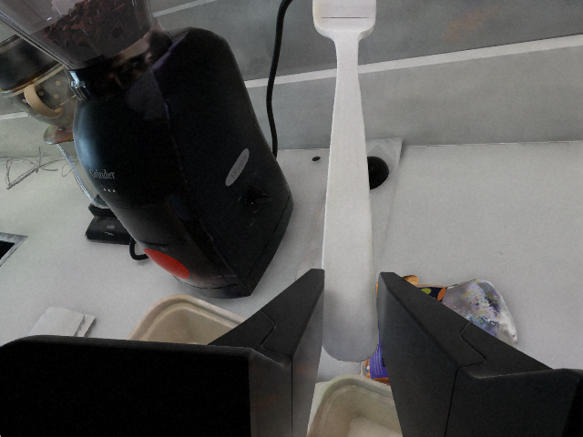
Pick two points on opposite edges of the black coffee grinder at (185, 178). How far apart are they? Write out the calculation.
Physical size ≈ 24.4 cm
Edges: (130, 45), (236, 298)
Size in pixels = √((236 − 130)² + (298 − 45)²) = 274 px
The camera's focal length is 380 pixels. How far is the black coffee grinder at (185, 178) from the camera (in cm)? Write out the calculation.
Distance = focal length × physical size ÷ size in pixels = 380 × 24.4 ÷ 274 = 33.8 cm
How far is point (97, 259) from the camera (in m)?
0.532
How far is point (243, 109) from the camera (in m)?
0.350
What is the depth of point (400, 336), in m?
0.084
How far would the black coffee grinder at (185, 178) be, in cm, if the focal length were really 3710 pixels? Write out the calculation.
Distance = focal length × physical size ÷ size in pixels = 3710 × 24.4 ÷ 274 = 330.4 cm
